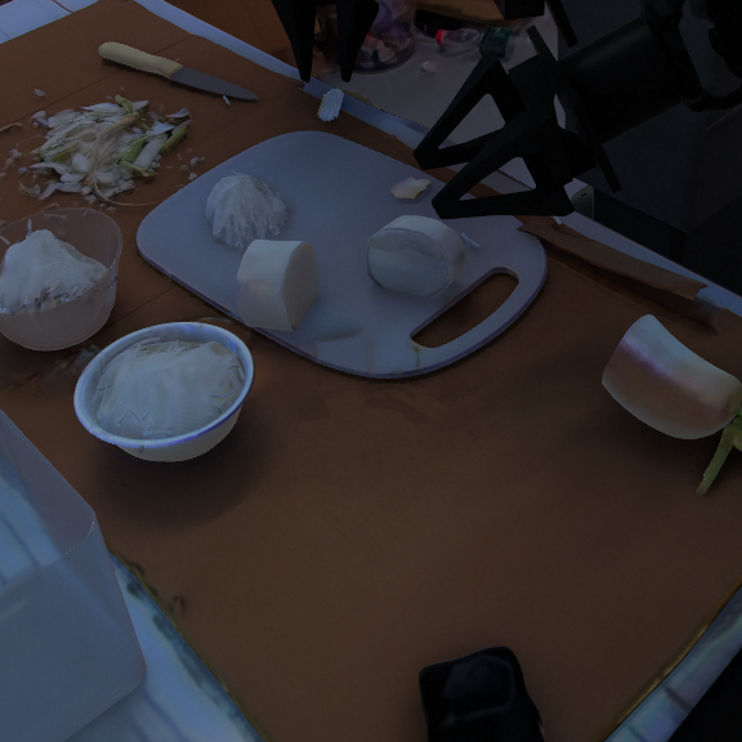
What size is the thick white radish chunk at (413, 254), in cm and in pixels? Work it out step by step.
Physical size ≈ 7.1 cm
Edge pixels: (367, 244), (464, 267)
Size in pixels = sqrt((464 - 367)^2 + (267 - 244)^2) = 100 px
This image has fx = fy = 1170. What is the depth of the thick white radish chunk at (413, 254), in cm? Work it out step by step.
Depth = focal length * physical size / size in pixels = 1170 * 7.1 / 100 = 83.1 cm
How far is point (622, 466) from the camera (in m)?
0.714
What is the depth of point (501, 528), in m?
0.689
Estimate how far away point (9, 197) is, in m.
1.001
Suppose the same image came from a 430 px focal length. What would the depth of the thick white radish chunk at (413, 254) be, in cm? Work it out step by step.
Depth = focal length * physical size / size in pixels = 430 * 7.1 / 100 = 30.5 cm
